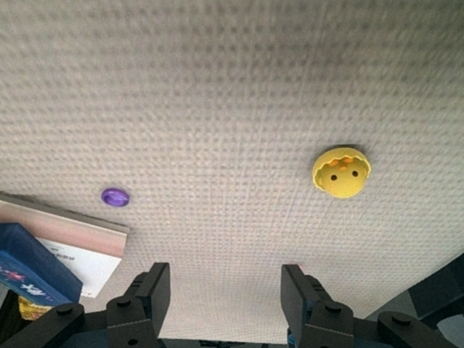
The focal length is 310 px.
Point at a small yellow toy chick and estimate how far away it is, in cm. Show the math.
Pixel: (335, 177)
Edges: (329, 163), (358, 192)
Size in pixels = sqrt((358 - 329)^2 + (192 - 163)^2) = 41 px
True size ≈ 3.3 cm
Distance from the camera = focal length * true size / size in pixels = 310 * 3.3 / 41 = 25.0 cm
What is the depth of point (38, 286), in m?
0.362
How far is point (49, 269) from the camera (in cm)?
35.8
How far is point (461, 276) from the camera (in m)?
0.523
